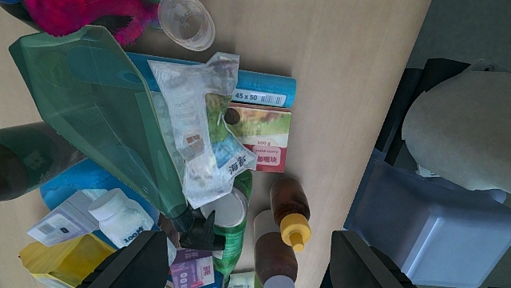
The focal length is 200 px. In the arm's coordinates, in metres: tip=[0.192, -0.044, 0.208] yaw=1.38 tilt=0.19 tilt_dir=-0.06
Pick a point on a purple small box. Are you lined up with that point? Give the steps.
Purple small box: pixel (184, 268)
Where the gripper would land: (249, 116)
Error right in the picture ~ -0.100 m
Error up in the picture ~ -0.213 m
Picture right, in the arm's axes = (cos(yaw), sin(yaw)) = (cos(1.38), sin(1.38)) = (0.190, 0.982)
Picture up, in the arm's axes = (-sin(yaw), cos(yaw)) = (-0.982, 0.190)
Move = error right * picture right + error up * picture up = -0.100 * (0.190, 0.982) + (-0.213) * (-0.982, 0.190) = (0.190, -0.139) m
New position = tip + move = (0.192, -0.044) + (0.190, -0.139) = (0.382, -0.183) m
Distance to move = sqrt(0.190**2 + (-0.139)**2) = 0.235 m
Lined up (within 0.02 m)? 0.235 >= 0.02, so no
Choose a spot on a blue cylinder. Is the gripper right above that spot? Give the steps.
Blue cylinder: pixel (246, 90)
Where the gripper would land: (249, 116)
Error right in the picture ~ -0.004 m
Error up in the picture ~ 0.038 m
Picture right, in the arm's axes = (cos(yaw), sin(yaw)) = (cos(1.38), sin(1.38)) = (0.190, 0.982)
Picture up, in the arm's axes = (-sin(yaw), cos(yaw)) = (-0.982, 0.190)
Move = error right * picture right + error up * picture up = -0.004 * (0.190, 0.982) + 0.038 * (-0.982, 0.190) = (-0.038, 0.003) m
New position = tip + move = (0.192, -0.044) + (-0.038, 0.003) = (0.154, -0.041) m
Distance to move = sqrt((-0.038)**2 + 0.003**2) = 0.038 m
Lined up (within 0.02 m)? 0.038 >= 0.02, so no
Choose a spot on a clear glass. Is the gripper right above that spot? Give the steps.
Clear glass: pixel (180, 17)
Where the gripper would land: (249, 116)
Error right in the picture ~ -0.089 m
Error up in the picture ~ 0.128 m
Picture right, in the arm's axes = (cos(yaw), sin(yaw)) = (cos(1.38), sin(1.38)) = (0.190, 0.982)
Picture up, in the arm's axes = (-sin(yaw), cos(yaw)) = (-0.982, 0.190)
Move = error right * picture right + error up * picture up = -0.089 * (0.190, 0.982) + 0.128 * (-0.982, 0.190) = (-0.143, -0.063) m
New position = tip + move = (0.192, -0.044) + (-0.143, -0.063) = (0.049, -0.107) m
Distance to move = sqrt((-0.143)**2 + (-0.063)**2) = 0.156 m
Lined up (within 0.02 m)? 0.156 >= 0.02, so no
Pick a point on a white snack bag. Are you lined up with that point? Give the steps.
White snack bag: pixel (215, 86)
Where the gripper would land: (249, 116)
Error right in the picture ~ -0.043 m
Error up in the picture ~ 0.045 m
Picture right, in the arm's axes = (cos(yaw), sin(yaw)) = (cos(1.38), sin(1.38)) = (0.190, 0.982)
Picture up, in the arm's axes = (-sin(yaw), cos(yaw)) = (-0.982, 0.190)
Move = error right * picture right + error up * picture up = -0.043 * (0.190, 0.982) + 0.045 * (-0.982, 0.190) = (-0.052, -0.034) m
New position = tip + move = (0.192, -0.044) + (-0.052, -0.034) = (0.140, -0.078) m
Distance to move = sqrt((-0.052)**2 + (-0.034)**2) = 0.062 m
Lined up (within 0.02 m)? 0.062 >= 0.02, so no
